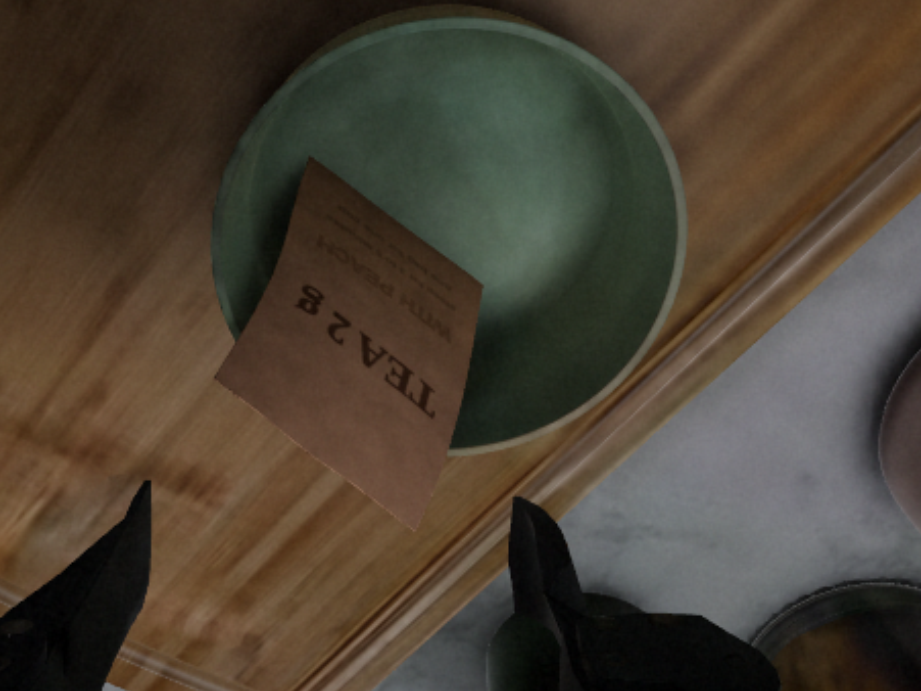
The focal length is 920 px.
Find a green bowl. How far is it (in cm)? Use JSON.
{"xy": [542, 215], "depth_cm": 26.7}
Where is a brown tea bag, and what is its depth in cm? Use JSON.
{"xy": [393, 315], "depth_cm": 24.8}
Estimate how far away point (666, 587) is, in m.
0.362
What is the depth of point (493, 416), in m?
0.249
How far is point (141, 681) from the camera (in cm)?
36.1
